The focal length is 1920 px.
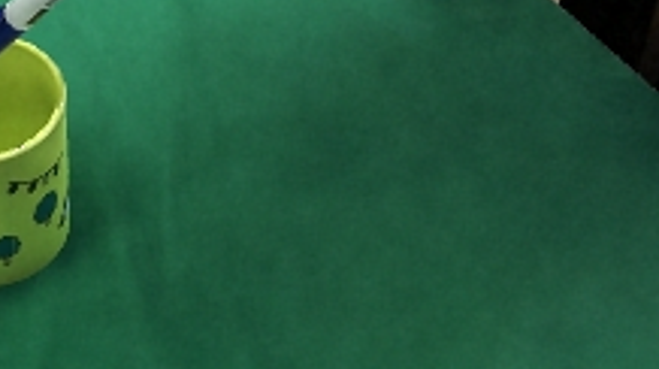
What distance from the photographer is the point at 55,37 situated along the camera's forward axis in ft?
3.479

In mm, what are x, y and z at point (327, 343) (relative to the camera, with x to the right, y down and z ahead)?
(-1, 77, 937)

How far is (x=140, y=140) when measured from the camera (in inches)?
39.75

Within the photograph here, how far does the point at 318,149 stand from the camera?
1.020m

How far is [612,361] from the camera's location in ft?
3.082

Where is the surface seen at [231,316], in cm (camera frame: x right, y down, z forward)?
(-4.8, 6.4, 93.9)

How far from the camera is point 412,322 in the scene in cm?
94.9

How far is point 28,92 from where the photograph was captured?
3.112ft

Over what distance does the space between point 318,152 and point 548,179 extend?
12.0 centimetres

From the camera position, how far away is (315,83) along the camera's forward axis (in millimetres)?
1051

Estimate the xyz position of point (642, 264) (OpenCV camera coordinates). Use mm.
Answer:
(156, 40, 983)

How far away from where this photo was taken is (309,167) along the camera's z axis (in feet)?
3.317

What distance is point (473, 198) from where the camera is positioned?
100.5 centimetres

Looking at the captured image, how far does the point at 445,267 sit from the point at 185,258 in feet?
0.427
